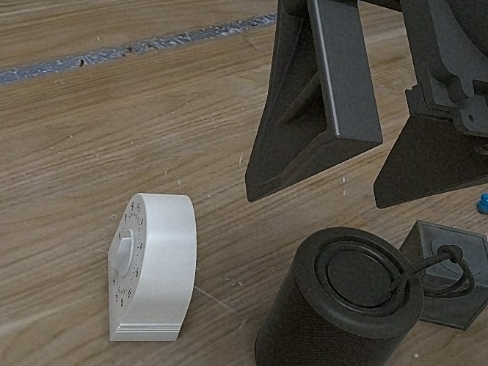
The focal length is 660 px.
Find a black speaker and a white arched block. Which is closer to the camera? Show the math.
Black speaker: pixel (352, 337), depth: about 36.6 cm
White arched block: pixel (136, 302), depth: about 40.9 cm
Comparison: 36.6 < 40.9
Closer: black speaker
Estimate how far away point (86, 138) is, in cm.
57.9
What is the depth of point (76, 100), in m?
0.61
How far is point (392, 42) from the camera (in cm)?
81.5
